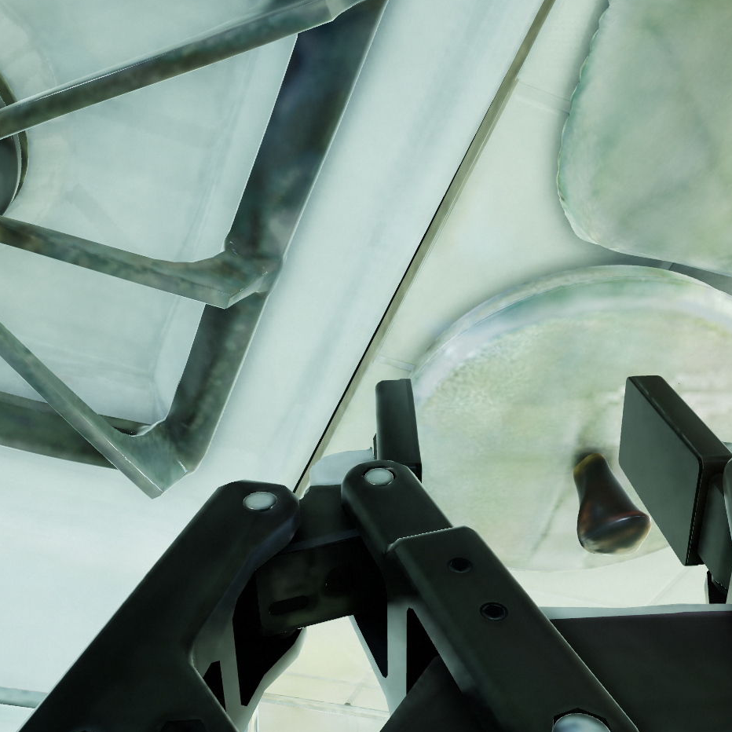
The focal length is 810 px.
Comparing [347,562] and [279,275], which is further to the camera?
[279,275]

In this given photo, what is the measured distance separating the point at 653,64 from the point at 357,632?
0.598ft

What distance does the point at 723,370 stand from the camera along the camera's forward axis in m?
0.28

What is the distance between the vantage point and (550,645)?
0.09 metres

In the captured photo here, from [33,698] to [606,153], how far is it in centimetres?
30.4

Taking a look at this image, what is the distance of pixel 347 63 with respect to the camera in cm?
23.4

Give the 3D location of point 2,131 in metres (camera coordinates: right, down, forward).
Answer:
(-0.101, -0.065, 0.222)

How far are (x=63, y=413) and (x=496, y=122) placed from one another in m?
0.18

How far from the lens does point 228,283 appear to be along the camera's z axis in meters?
0.26

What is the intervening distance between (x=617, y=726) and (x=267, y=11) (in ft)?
0.62

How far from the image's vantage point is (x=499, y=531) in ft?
1.10

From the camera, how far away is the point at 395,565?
0.10 m

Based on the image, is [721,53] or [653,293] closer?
[721,53]

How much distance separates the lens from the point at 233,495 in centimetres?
12.2

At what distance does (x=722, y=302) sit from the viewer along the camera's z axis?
27.1 centimetres

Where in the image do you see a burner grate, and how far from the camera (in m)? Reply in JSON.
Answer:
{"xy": [341, 27], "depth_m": 0.227}

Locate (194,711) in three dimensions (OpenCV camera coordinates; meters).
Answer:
(-0.018, 0.036, 0.083)
